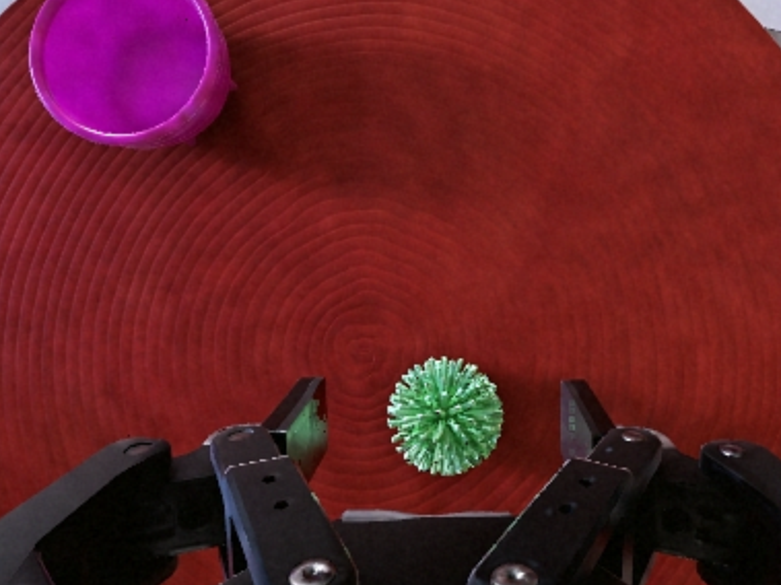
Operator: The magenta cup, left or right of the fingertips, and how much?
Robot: 12.3 centimetres to the left
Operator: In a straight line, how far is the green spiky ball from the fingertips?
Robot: about 1.7 centimetres
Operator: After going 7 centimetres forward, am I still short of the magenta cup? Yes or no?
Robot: no
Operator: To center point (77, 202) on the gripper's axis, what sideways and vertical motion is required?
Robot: 13.5 centimetres to the left and 5.6 centimetres up
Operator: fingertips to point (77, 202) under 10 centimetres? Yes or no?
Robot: no
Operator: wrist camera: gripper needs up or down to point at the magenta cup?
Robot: up
